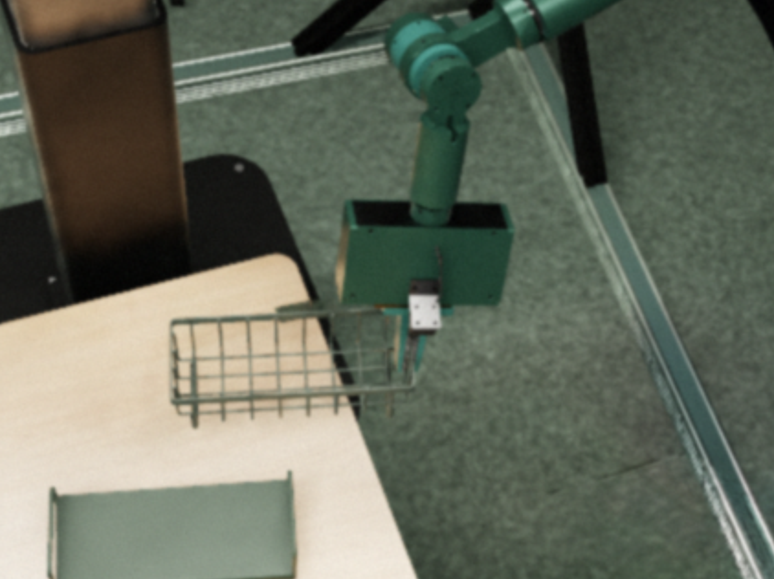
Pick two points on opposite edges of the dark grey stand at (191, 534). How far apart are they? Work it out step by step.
True size ≈ 23.5 cm
Endpoints: (48, 544), (295, 527)
Size in pixels = sqrt((295 - 48)^2 + (544 - 527)^2) = 248 px
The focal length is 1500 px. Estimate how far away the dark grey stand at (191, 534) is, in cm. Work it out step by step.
Distance from the camera = focal length * true size / size in pixels = 1500 * 23.5 / 248 = 142.1 cm
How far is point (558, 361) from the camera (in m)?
2.377
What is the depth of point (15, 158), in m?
2.487
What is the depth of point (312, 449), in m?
1.552
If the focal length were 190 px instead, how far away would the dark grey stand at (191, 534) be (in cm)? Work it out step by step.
Distance from the camera = focal length * true size / size in pixels = 190 * 23.5 / 248 = 18.0 cm
